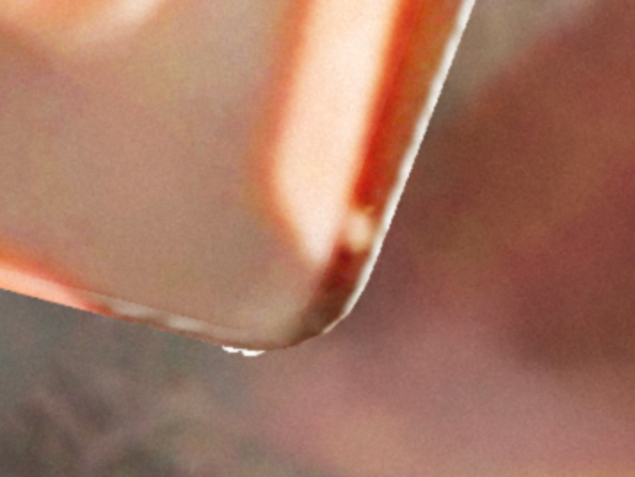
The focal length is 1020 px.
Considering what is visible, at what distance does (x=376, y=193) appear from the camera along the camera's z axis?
0.093 meters

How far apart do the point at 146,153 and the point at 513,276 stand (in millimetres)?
65

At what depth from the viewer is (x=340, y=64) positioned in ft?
0.291

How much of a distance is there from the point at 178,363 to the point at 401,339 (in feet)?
0.114

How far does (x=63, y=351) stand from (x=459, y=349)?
62 millimetres

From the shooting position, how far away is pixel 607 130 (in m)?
0.134

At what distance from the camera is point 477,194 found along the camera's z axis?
14.0 centimetres

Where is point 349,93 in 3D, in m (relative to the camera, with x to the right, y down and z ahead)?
(0.003, -0.013, 0.090)

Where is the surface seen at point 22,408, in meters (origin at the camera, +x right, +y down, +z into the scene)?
(-0.048, 0.027, 0.164)

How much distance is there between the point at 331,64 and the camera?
0.089 metres

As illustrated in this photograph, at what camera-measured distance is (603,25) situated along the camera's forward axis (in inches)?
5.13

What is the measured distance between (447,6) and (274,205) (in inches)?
0.94

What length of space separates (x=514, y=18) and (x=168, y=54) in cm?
5.8

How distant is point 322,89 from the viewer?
0.090 meters

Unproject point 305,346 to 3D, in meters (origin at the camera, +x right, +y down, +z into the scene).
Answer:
(-0.002, 0.016, 0.152)

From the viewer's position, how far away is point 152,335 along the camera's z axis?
0.512 ft

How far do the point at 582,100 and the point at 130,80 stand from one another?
0.066m

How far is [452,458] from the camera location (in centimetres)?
15.2
